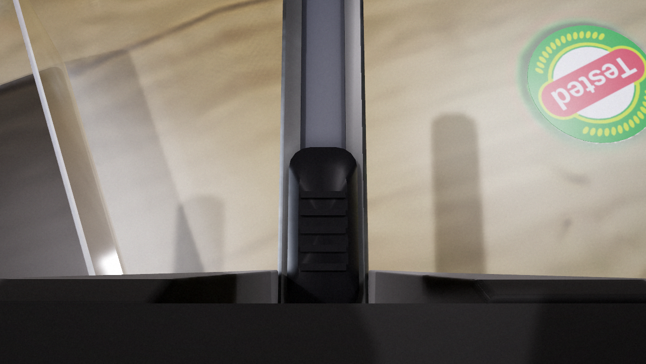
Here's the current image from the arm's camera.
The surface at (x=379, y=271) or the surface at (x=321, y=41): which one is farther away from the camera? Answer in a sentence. That would be the surface at (x=321, y=41).
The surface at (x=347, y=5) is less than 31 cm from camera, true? Yep.
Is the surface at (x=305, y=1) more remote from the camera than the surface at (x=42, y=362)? Yep.
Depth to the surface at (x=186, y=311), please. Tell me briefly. Around 4.1 cm.
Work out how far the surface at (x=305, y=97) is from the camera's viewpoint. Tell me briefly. 13.2 cm.
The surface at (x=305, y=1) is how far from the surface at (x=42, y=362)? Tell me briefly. Just about 11.9 cm.
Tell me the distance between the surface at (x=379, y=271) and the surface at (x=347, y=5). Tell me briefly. Close to 7.2 cm.
